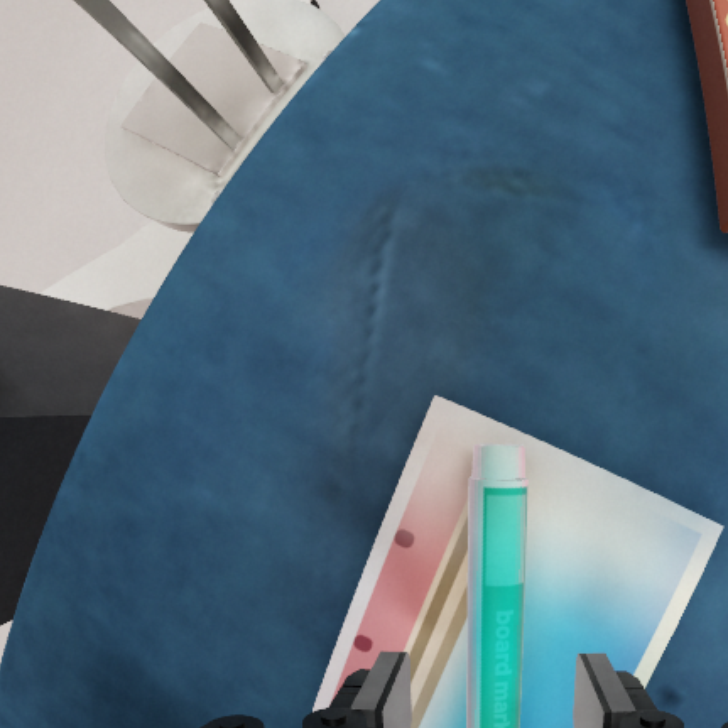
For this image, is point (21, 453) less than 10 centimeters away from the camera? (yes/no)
No.
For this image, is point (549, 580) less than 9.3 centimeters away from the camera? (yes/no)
No.
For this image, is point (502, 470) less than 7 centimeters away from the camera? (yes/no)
No.
